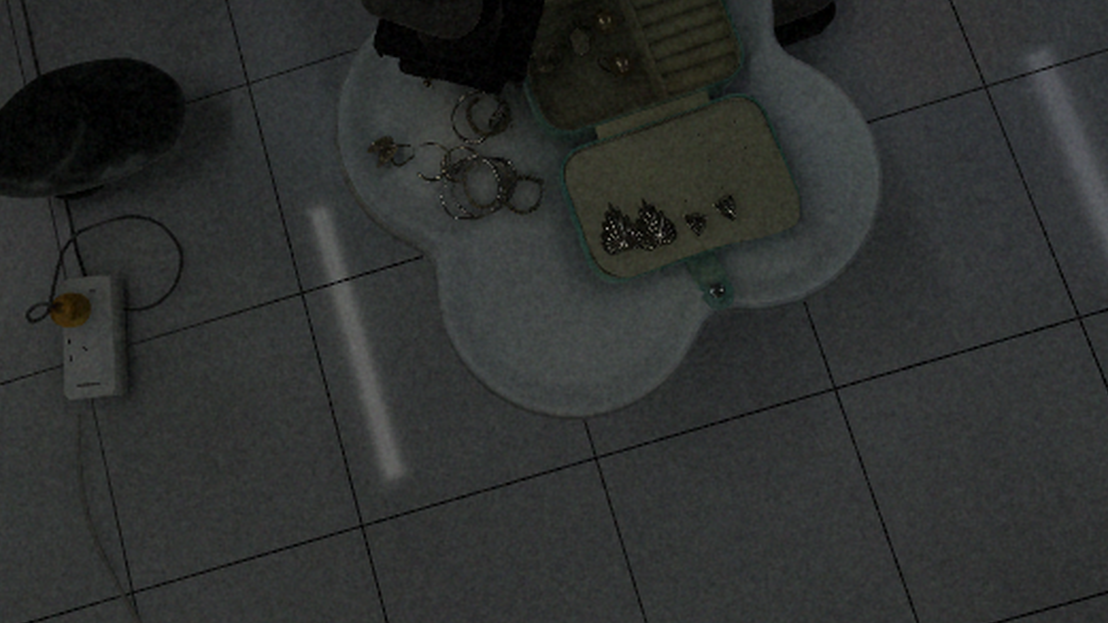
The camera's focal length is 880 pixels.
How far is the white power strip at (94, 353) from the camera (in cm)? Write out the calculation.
Real span ≈ 15.3 cm
Edge pixels: (92, 276), (96, 397)
Span in the image = √((96 - 92)² + (397 - 276)²) = 121 px
Depth = focal length · real span / span in the image = 880 · 15.3 / 121 = 111.3 cm
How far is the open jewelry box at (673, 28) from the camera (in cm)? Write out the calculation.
Real span ≈ 5.9 cm
Edge pixels: (646, 39), (720, 10)
Span in the image = √((720 - 646)² + (39 - 10)²) = 79 px
Depth = focal length · real span / span in the image = 880 · 5.9 / 79 = 65.7 cm
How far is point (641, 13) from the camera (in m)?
0.66
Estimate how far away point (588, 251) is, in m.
0.63
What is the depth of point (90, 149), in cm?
100.0
